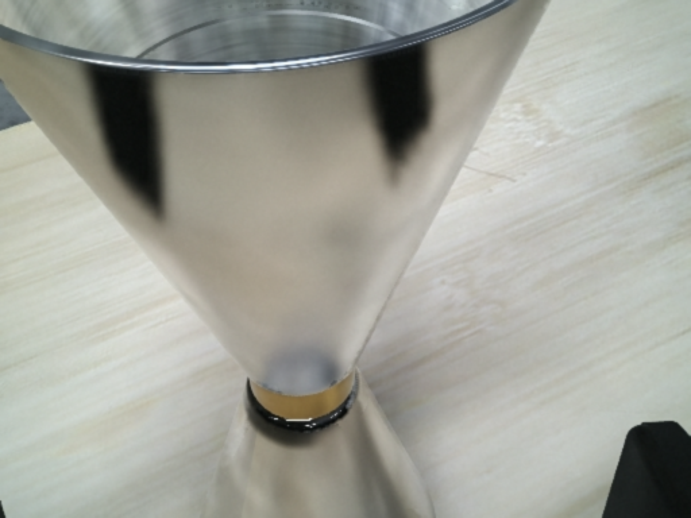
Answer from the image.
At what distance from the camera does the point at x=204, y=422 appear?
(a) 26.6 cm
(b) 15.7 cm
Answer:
b
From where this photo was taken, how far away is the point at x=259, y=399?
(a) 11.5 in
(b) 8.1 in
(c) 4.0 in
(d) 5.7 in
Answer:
c
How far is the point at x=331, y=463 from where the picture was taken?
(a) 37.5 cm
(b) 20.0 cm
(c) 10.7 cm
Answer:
c
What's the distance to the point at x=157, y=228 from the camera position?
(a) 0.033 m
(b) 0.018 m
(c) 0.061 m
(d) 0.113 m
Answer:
c
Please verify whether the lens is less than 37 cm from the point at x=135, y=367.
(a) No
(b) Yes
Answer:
b
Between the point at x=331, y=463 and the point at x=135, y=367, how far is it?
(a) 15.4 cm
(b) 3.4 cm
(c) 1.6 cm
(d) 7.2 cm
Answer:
d
